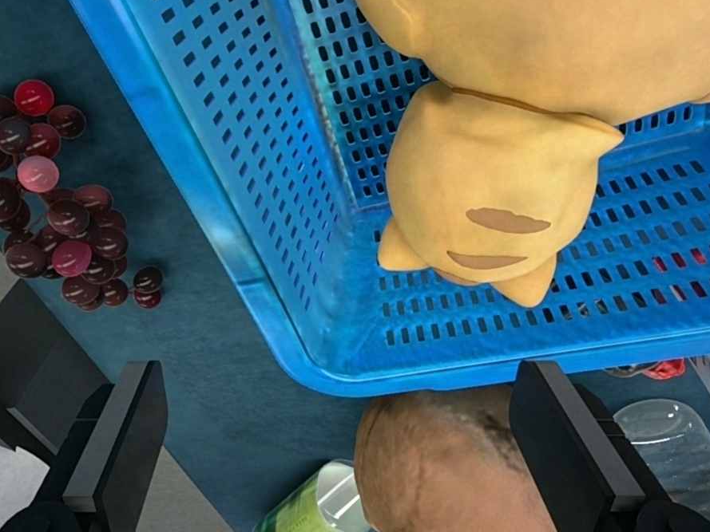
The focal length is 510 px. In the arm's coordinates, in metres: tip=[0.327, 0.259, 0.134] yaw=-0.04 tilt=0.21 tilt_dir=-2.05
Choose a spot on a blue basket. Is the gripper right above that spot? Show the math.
Blue basket: pixel (119, 1)
Going straight down, the gripper lands at: (351, 106)
Gap right in the image ≈ -0.069 m
Gap up in the image ≈ 0.071 m
Image right, in the arm's axes = (cos(yaw), sin(yaw)) = (cos(-0.04), sin(-0.04)) = (0.999, -0.040)
Image up, in the arm's axes = (-sin(yaw), cos(yaw)) = (0.040, 0.999)
Move = gap right × image right + gap up × image up = -0.069 × (0.999, -0.040) + 0.071 × (0.040, 0.999) = (-0.066, 0.074) m
New position = tip + move = (0.327, 0.259) + (-0.066, 0.074) = (0.261, 0.333) m
Length of the move = √((-0.066)² + 0.074²) = 0.099 m
Lined up (within 0.02 m)? 0.099 ≥ 0.02, so no
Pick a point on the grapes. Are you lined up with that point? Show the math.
Grapes: pixel (87, 242)
Going straight down, the gripper lands at: (351, 106)
Gap right in the image ≈ -0.135 m
Gap up in the image ≈ -0.060 m
Image right, in the arm's axes = (cos(yaw), sin(yaw)) = (cos(-0.04), sin(-0.04)) = (0.999, -0.040)
Image up, in the arm's axes = (-sin(yaw), cos(yaw)) = (0.040, 0.999)
Move = gap right × image right + gap up × image up = -0.135 × (0.999, -0.040) + (-0.060) × (0.040, 0.999) = (-0.137, -0.055) m
New position = tip + move = (0.327, 0.259) + (-0.137, -0.055) = (0.190, 0.204) m
Length of the move = √((-0.137)² + (-0.055)²) = 0.148 m
Lined up (within 0.02 m)? 0.148 ≥ 0.02, so no
